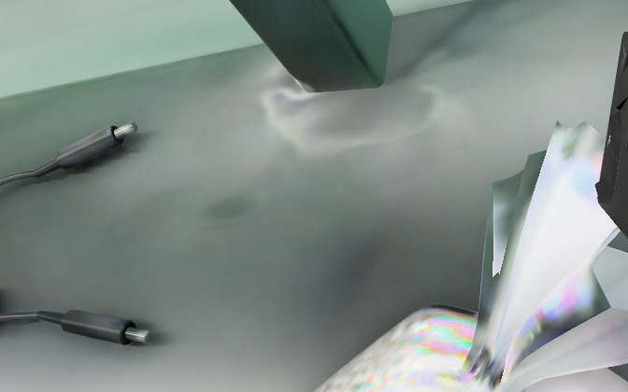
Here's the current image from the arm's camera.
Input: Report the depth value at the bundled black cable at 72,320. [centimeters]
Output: 30 centimeters
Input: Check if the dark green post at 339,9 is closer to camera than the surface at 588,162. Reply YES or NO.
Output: NO
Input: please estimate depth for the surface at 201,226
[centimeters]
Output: 31 centimeters
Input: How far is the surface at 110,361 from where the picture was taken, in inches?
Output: 12 inches
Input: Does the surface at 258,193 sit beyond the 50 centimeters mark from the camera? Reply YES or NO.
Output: NO
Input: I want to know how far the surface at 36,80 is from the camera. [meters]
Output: 0.42 meters
